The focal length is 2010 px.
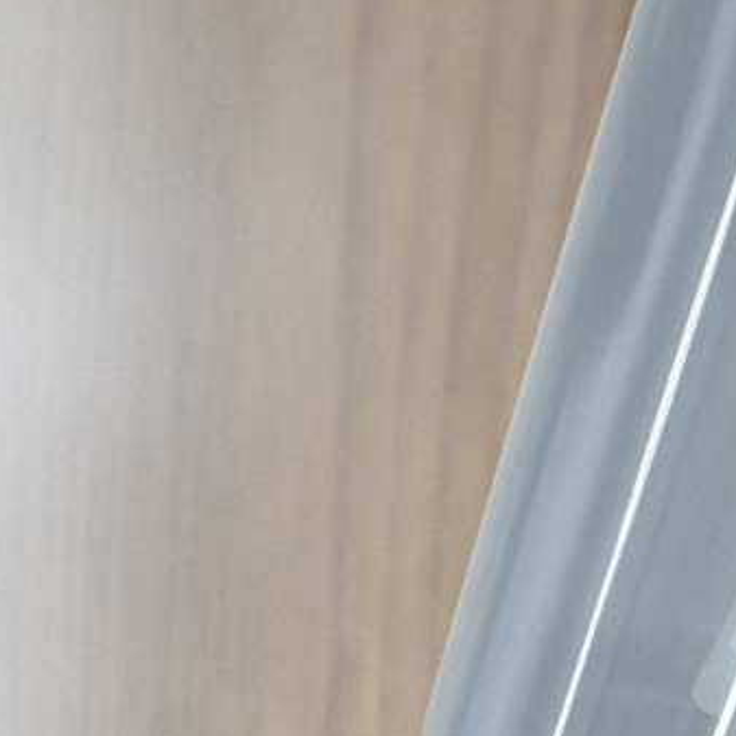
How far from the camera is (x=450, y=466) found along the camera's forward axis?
0.31 metres

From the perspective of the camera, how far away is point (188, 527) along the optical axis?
346mm

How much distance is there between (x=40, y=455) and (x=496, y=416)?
0.319 ft

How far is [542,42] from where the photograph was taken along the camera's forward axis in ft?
0.91

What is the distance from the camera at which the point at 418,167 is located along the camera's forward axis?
29.5cm

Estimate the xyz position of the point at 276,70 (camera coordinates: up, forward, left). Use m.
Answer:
(0.045, 0.303, 0.014)

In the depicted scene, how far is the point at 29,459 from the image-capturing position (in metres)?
0.36

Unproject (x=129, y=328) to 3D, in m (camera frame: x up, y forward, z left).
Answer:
(0.007, 0.338, 0.040)

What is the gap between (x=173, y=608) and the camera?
1.165 feet

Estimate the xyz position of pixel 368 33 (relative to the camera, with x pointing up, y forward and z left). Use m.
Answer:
(0.049, 0.292, 0.000)

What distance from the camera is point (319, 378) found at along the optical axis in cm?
31.9

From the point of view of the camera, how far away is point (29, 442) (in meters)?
0.36

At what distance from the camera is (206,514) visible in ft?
1.12
